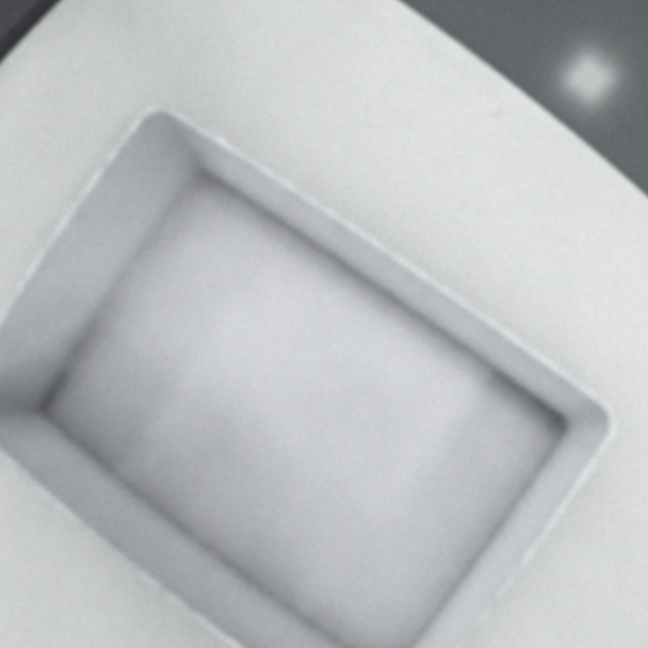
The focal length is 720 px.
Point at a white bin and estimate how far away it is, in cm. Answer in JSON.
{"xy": [358, 439], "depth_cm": 22.5}
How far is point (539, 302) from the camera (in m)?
0.230
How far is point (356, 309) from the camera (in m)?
0.227
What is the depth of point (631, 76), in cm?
99.4
